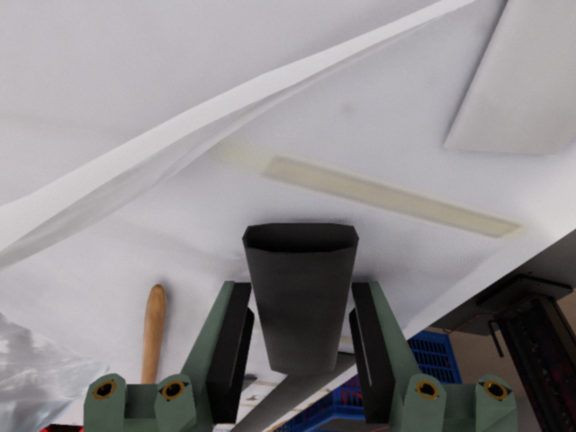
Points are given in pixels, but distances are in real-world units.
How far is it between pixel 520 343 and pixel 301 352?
97.1 centimetres

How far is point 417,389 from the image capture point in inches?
3.70

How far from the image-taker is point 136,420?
0.096m

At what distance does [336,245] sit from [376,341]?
37mm

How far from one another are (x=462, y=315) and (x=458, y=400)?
1082mm

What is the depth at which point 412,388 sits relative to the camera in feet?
0.310

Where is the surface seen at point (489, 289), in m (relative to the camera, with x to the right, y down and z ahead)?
(0.560, 0.204, 0.906)

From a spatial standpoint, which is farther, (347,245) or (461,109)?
(347,245)

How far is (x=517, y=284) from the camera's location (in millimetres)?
858

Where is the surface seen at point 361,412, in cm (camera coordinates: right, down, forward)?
(34.0, 90.7, 153.3)

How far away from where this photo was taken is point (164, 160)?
5.5cm

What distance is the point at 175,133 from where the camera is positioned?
0.018 metres

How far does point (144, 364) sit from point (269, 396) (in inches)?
4.85

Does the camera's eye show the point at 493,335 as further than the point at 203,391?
Yes

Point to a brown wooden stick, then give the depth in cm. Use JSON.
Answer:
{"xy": [149, 347], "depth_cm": 19.9}

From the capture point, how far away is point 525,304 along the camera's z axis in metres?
0.854

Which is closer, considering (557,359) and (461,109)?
(461,109)

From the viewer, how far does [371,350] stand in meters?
0.114

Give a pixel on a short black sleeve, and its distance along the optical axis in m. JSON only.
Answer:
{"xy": [283, 261], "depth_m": 0.113}
